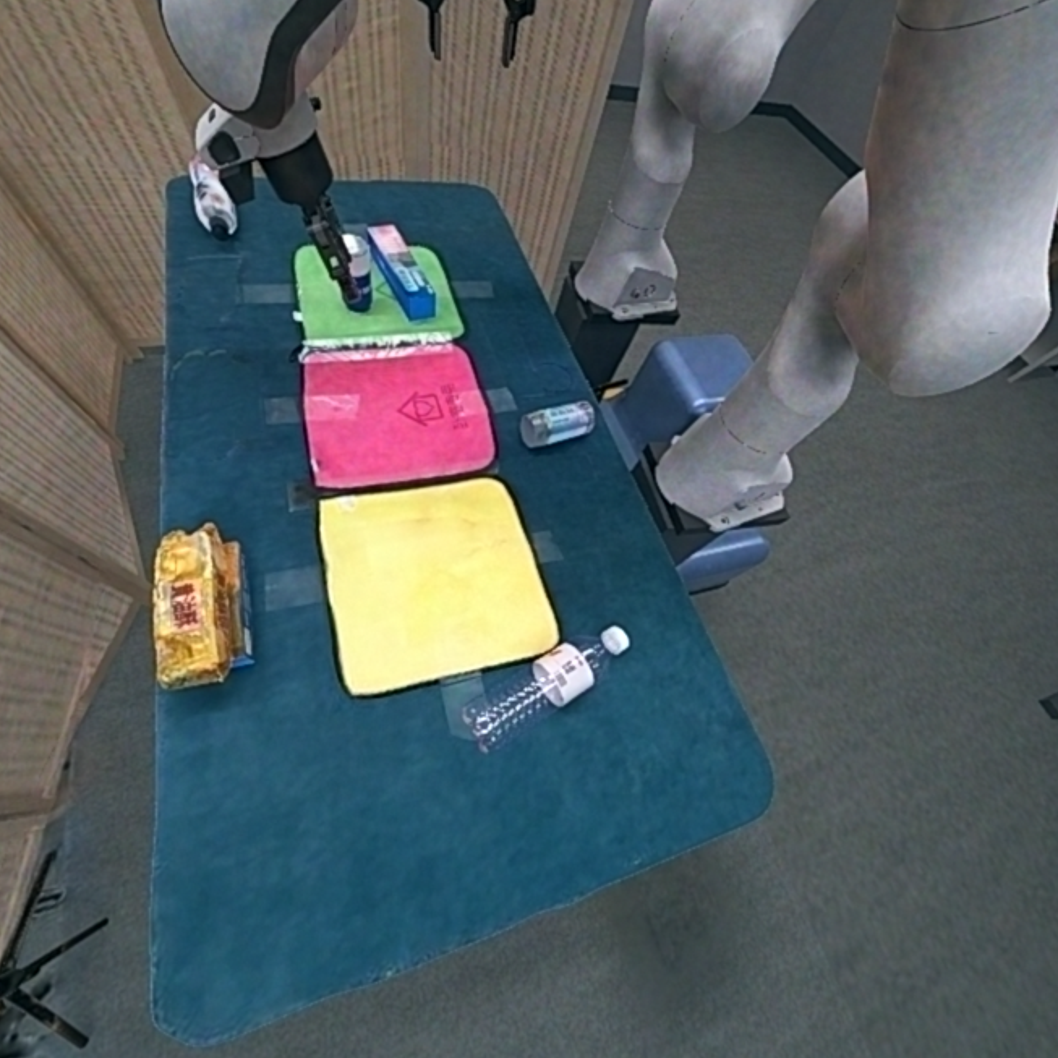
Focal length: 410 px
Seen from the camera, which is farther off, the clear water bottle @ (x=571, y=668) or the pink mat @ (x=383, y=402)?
The pink mat sits farther back.

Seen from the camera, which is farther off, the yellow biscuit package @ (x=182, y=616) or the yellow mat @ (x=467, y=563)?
The yellow mat sits farther back.

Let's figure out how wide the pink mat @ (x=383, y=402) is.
Just about 0.348 m.

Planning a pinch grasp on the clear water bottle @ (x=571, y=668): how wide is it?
0.058 m wide.

